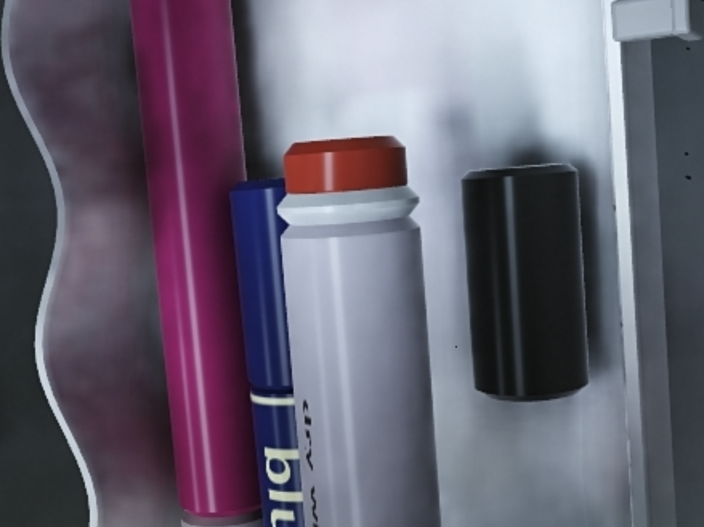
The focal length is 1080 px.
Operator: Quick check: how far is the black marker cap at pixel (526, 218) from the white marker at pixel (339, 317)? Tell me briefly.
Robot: Just about 37 mm.
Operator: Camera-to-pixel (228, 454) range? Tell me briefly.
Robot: That's 163 mm.
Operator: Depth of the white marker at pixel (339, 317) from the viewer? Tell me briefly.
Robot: About 110 mm from the camera.
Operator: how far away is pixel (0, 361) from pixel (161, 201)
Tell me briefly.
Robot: I get 251 mm.
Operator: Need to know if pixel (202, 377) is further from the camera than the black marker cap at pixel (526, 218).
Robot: Yes
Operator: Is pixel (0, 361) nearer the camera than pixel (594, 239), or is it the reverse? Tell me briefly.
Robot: Closer: pixel (594, 239)
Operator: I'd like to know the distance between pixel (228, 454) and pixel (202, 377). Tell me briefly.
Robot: About 12 mm apart.
